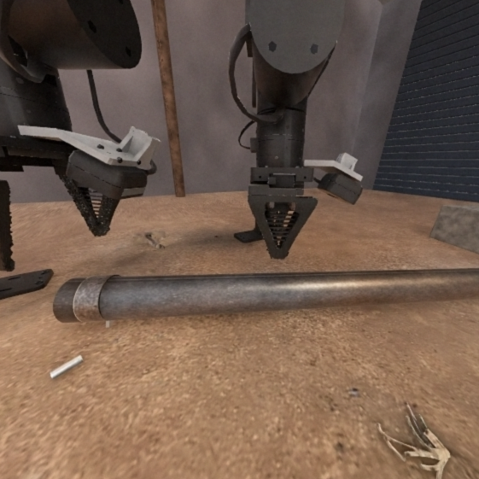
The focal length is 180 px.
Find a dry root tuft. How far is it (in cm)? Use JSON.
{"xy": [440, 454], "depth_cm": 13.9}
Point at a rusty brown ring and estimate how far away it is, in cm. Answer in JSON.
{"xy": [89, 296], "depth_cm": 21.9}
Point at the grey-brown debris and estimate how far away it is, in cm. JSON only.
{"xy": [154, 236], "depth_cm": 52.1}
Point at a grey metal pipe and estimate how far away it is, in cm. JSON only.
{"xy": [194, 294], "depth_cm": 23.9}
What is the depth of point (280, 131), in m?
0.19
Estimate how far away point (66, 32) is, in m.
0.11
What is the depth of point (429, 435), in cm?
15.1
